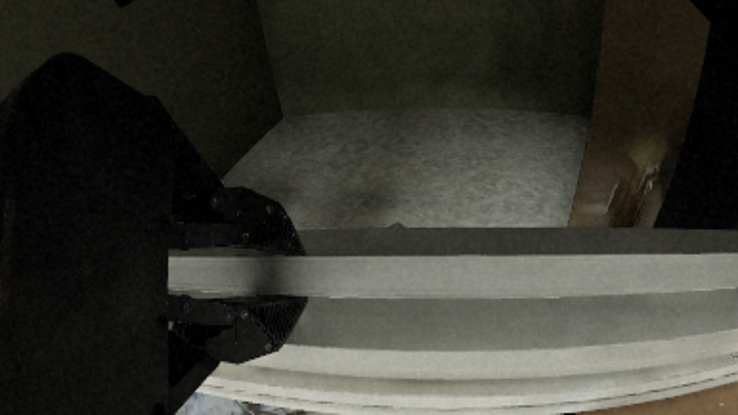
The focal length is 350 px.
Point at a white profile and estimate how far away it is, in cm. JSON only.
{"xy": [616, 276], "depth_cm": 15.2}
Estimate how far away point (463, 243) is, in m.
0.23
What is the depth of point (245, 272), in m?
0.17
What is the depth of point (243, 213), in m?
0.13
